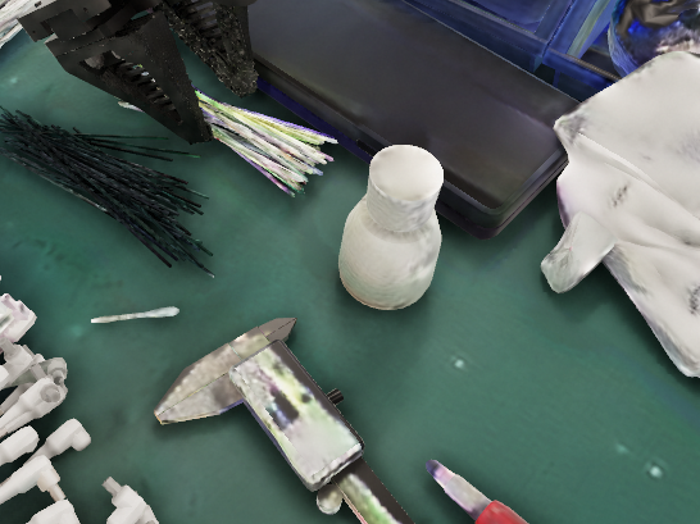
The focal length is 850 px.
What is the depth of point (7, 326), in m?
0.369
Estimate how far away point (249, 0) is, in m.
0.348
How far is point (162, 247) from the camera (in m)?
0.408
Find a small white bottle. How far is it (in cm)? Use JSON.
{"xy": [389, 260], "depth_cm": 36.8}
